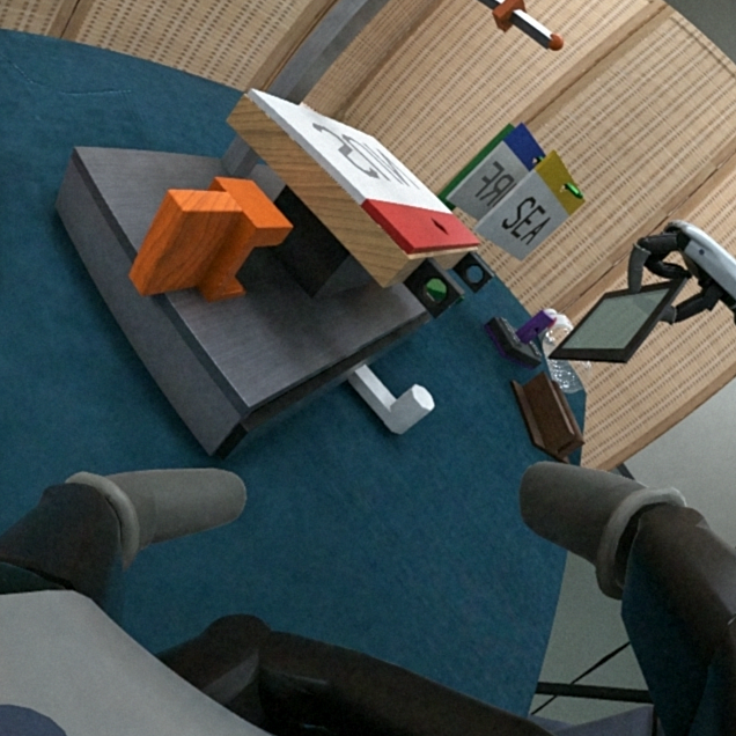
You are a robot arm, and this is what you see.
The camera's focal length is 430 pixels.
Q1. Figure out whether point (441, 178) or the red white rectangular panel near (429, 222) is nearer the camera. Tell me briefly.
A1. the red white rectangular panel near (429, 222)

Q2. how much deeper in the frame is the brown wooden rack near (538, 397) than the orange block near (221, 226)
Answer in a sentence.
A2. The brown wooden rack near (538, 397) is 291 millimetres farther back.

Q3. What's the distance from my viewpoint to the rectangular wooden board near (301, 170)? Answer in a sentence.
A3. I'd say 160 millimetres.

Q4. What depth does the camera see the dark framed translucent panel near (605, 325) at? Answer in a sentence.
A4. The camera is 365 millimetres from the dark framed translucent panel near (605, 325).

